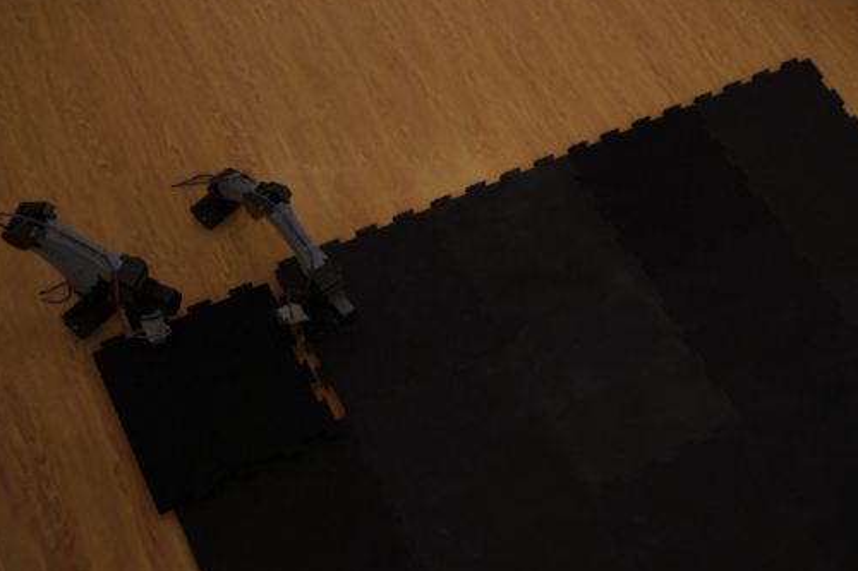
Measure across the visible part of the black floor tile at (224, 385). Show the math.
Actual size ≈ 46.8 cm
Edge pixels: (124, 432), (294, 353)
Apparent size = √((294 - 124)² + (432 - 353)²) = 187 px
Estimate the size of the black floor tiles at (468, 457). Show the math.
Actual size ≈ 48.0 cm
Edge pixels: (427, 379), (511, 539)
Apparent size = √((511 - 427)² + (539 - 379)²) = 181 px
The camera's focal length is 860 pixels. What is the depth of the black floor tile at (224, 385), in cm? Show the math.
Distance from the camera = focal length × actual size / apparent size = 860 × 46.8 / 187 = 215.2 cm
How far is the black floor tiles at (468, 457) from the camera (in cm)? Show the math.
Distance from the camera = focal length × actual size / apparent size = 860 × 48.0 / 181 = 228.1 cm
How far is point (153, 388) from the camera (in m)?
2.200
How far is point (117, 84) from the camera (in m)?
2.575
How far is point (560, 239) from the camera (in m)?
2.502
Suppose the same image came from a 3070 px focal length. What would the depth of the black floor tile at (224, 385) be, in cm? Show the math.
Distance from the camera = focal length × actual size / apparent size = 3070 × 46.8 / 187 = 768.3 cm
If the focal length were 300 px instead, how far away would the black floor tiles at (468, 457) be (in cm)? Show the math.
Distance from the camera = focal length × actual size / apparent size = 300 × 48.0 / 181 = 79.6 cm
